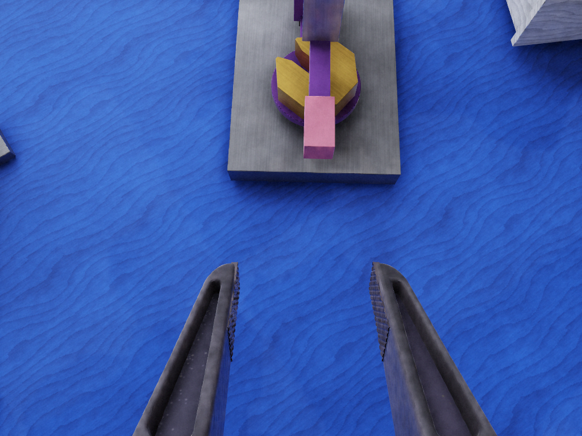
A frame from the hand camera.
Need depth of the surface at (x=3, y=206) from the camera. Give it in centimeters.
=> Roughly 27.8 cm.
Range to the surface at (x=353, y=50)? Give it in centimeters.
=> Roughly 28.8 cm.
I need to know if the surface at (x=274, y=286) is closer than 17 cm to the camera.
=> No.
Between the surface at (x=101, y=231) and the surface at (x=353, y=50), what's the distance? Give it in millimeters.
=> Roughly 190 mm.
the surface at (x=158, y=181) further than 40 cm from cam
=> No.
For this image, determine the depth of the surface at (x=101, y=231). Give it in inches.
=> Roughly 10.8 in.
